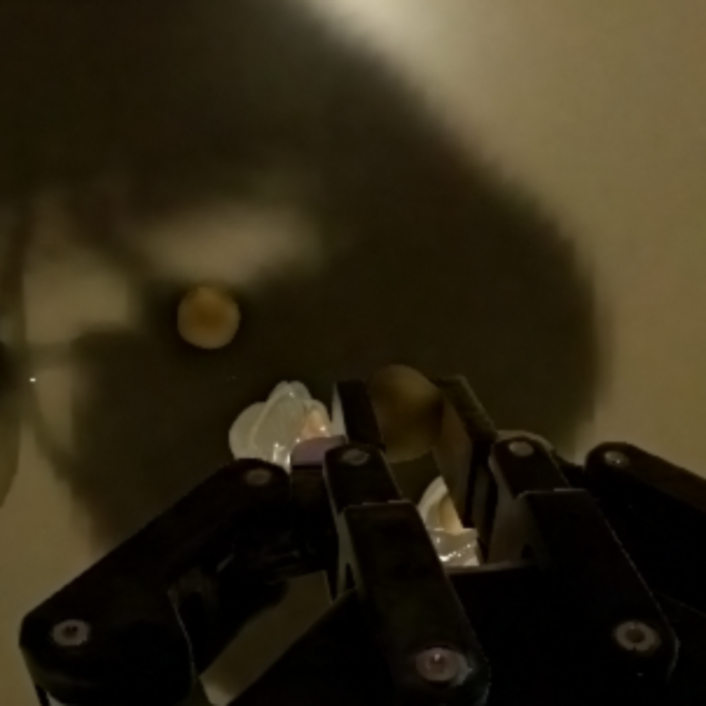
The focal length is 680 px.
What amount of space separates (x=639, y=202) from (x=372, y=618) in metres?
0.246

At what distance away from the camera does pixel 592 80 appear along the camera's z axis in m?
0.254

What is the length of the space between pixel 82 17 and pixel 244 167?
0.297 feet

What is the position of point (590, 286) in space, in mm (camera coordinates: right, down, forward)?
(103, -28, 281)

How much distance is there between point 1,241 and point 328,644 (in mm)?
237

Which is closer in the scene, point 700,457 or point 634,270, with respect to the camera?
point 634,270

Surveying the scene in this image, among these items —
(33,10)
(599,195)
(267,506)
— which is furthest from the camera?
(599,195)

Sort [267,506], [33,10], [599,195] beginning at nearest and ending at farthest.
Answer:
[267,506] → [33,10] → [599,195]

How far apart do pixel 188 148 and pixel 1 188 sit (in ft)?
0.268

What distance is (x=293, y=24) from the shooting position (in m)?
0.238

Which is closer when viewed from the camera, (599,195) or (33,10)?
(33,10)

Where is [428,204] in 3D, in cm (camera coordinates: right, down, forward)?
(3.1, -5.9, 26.4)

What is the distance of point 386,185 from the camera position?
0.855ft

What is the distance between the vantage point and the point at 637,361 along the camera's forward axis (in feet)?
0.965

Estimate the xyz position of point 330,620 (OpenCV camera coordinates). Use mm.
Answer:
(-3, 37, 88)

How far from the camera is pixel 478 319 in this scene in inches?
11.06

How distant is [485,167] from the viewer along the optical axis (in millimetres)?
261

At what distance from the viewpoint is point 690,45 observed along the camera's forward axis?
0.825 feet

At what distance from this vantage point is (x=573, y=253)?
0.276 m

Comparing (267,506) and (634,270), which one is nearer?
(267,506)

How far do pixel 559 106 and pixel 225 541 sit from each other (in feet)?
0.742

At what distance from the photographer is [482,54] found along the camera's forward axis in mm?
247
